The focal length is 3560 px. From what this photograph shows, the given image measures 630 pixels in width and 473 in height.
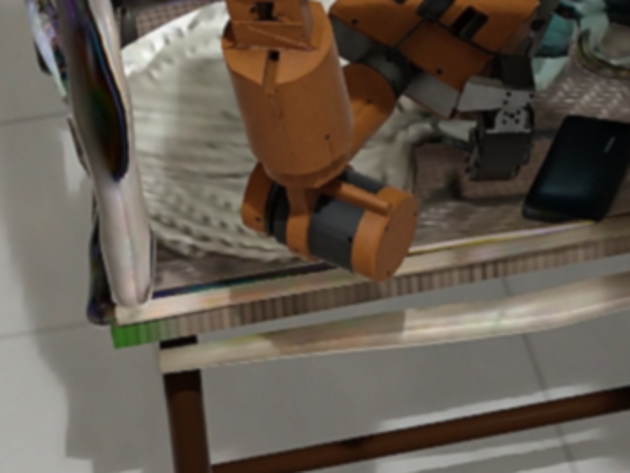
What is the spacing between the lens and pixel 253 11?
88.91 inches

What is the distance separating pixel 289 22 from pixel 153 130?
1.773 ft

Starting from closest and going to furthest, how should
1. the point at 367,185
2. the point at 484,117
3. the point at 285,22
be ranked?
1. the point at 285,22
2. the point at 367,185
3. the point at 484,117

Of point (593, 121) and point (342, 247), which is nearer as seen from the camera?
point (342, 247)

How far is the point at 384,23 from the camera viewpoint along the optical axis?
258.1cm

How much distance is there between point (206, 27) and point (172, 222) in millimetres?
244

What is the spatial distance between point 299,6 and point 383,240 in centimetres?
23.6

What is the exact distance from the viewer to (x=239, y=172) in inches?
108.00

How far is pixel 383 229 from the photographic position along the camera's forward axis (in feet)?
7.90

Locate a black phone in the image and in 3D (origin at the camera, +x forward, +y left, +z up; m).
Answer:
(577, 188), at (2.699, -0.199, 0.036)

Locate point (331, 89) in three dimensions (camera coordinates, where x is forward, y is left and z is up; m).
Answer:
(2.304, -0.011, 0.095)

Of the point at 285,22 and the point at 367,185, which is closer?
the point at 285,22

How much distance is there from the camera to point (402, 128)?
277.5 centimetres

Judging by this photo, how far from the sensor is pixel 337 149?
92.56 inches

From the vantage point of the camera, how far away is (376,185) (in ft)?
7.98

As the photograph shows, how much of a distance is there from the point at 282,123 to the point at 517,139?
1.125 feet

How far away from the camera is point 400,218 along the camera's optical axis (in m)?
2.43

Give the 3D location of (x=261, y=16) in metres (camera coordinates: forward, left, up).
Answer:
(2.261, 0.034, 0.139)
